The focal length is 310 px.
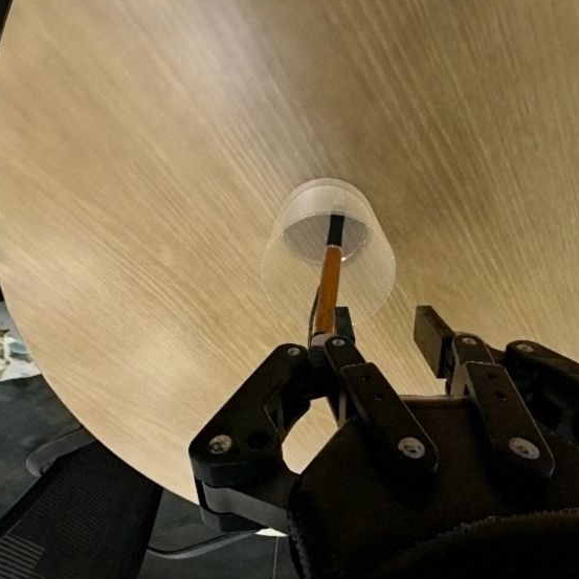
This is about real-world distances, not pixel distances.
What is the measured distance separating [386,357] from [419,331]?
18.6cm

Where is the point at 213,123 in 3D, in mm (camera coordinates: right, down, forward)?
(-55, -121, 230)

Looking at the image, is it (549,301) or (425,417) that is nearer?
(425,417)

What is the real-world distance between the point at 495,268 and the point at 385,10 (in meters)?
0.213

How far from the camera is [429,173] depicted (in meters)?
0.233

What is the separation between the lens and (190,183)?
10.01 inches

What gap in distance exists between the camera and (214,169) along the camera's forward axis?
24.7 cm

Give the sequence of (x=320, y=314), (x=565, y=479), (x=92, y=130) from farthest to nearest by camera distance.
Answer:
(x=92, y=130)
(x=320, y=314)
(x=565, y=479)

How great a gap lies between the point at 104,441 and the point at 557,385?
537 mm

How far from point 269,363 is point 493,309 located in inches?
10.69

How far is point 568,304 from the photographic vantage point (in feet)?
0.919

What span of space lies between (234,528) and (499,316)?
30.9cm

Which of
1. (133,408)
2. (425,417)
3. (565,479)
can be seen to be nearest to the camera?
(565,479)

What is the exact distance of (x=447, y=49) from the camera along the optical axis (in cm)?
19.4

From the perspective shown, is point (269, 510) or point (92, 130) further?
point (92, 130)

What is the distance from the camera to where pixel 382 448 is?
0.074 meters

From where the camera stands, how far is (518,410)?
3.09 inches

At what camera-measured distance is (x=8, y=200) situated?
0.906ft

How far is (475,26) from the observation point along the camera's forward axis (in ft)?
0.613

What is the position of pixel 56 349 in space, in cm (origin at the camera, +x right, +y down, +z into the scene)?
(-26.3, 6.8, 36.6)

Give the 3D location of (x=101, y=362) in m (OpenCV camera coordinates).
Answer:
(-0.218, 0.086, 0.373)

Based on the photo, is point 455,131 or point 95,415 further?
point 95,415

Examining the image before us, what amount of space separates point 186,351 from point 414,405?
0.993 feet
